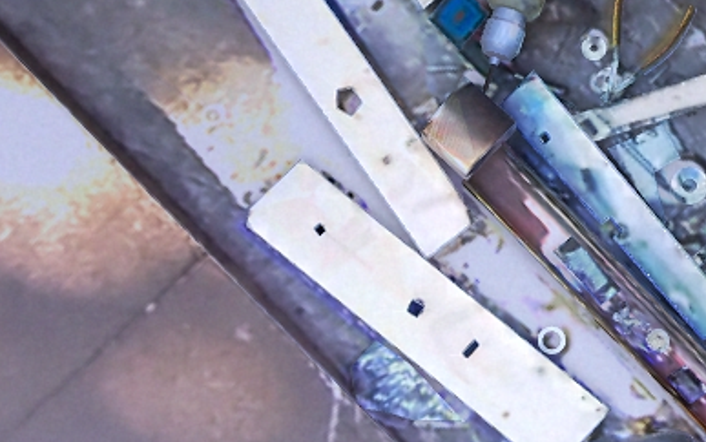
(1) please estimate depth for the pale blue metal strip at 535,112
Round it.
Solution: About 2.2 meters
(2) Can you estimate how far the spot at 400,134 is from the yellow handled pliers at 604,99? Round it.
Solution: About 0.2 meters
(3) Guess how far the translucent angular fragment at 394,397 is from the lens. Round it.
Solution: About 2.2 meters
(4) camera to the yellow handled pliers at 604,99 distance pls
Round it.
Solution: About 2.2 meters
